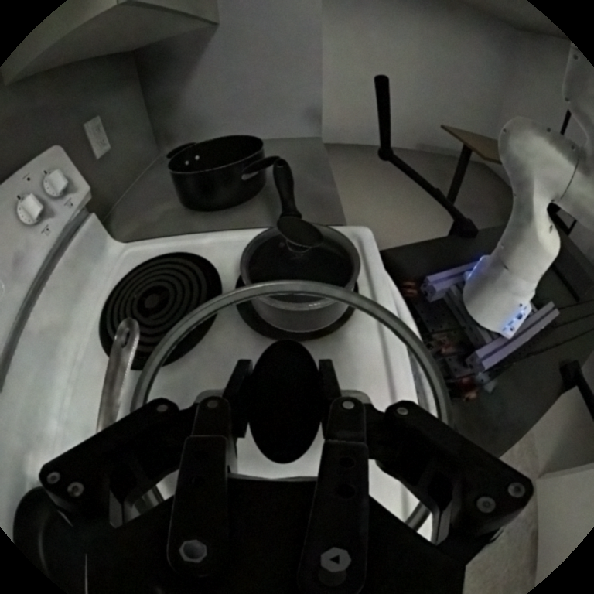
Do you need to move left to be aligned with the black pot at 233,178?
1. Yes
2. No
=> 1
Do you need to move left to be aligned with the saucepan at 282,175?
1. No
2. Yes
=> 2
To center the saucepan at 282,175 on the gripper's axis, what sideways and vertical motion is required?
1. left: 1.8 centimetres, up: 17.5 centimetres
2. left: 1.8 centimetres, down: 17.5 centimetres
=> 1
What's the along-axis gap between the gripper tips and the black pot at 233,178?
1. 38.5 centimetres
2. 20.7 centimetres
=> 1
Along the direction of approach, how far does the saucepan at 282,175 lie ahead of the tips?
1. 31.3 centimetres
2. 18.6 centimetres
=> 1
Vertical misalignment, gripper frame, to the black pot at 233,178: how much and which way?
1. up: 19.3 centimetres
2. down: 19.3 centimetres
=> 1
